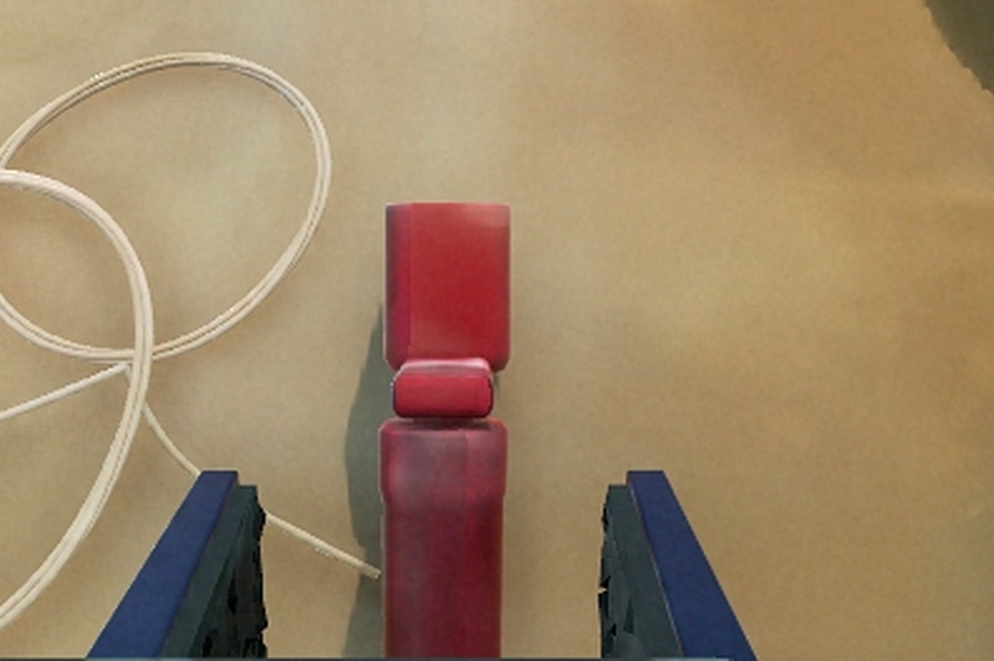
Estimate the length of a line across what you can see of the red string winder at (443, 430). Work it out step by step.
True span ≈ 1.5 cm
Edges: (378, 429), (508, 431)
Span in pixels = √((508 - 378)² + (431 - 429)²) = 130 px
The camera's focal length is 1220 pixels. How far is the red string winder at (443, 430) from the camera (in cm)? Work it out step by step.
Distance = focal length · true span / span in pixels = 1220 · 1.5 / 130 = 14.1 cm
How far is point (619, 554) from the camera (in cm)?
10.8
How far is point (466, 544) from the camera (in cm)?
13.7
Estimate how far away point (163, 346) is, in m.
0.187
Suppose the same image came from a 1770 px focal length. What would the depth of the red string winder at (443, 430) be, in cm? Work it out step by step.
Distance = focal length · true span / span in pixels = 1770 · 1.5 / 130 = 20.4 cm
